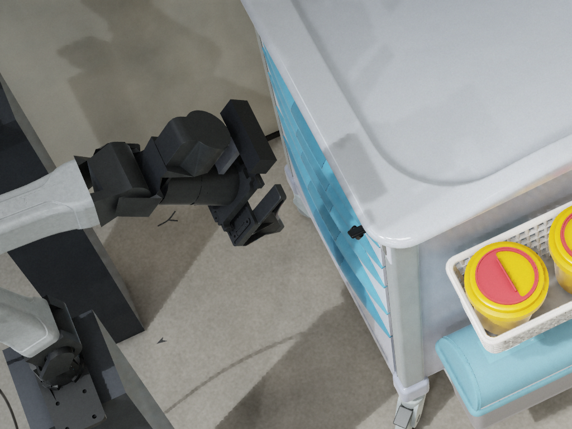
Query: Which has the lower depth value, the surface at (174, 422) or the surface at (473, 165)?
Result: the surface at (473, 165)
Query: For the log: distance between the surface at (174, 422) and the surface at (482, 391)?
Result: 0.82 m
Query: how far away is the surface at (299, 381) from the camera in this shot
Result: 2.64 m
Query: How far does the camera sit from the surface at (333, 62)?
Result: 1.89 m
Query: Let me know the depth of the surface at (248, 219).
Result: 1.46 m
